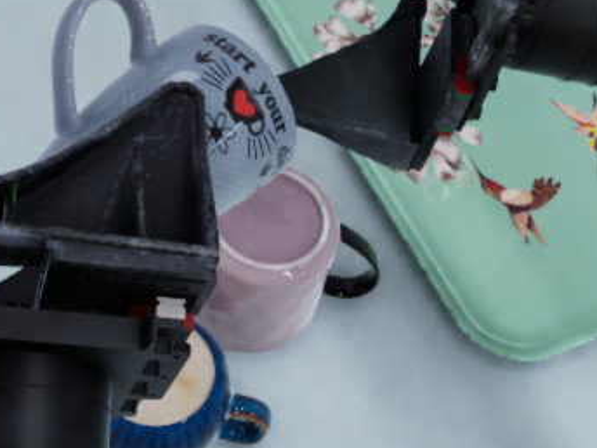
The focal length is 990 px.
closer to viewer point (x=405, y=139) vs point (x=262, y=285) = point (x=405, y=139)
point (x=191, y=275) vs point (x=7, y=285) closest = point (x=191, y=275)
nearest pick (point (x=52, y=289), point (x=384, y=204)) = point (x=52, y=289)
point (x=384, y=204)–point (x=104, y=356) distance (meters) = 0.385
